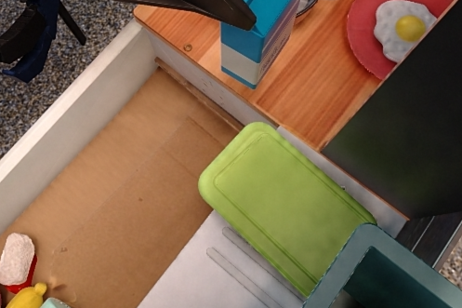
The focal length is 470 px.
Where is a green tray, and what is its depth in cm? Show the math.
Position in the image: (255, 164)
Opposite edges: (247, 241), (318, 167)
Size in pixels = √((318 - 247)² + (241 - 167)²) = 103 px
Actual size ≈ 7.4 cm
Distance = focal length × actual size / size in pixels = 470 × 7.4 / 103 = 33.8 cm
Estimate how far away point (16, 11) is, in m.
1.021
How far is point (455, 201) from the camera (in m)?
0.258
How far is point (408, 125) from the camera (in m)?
0.223
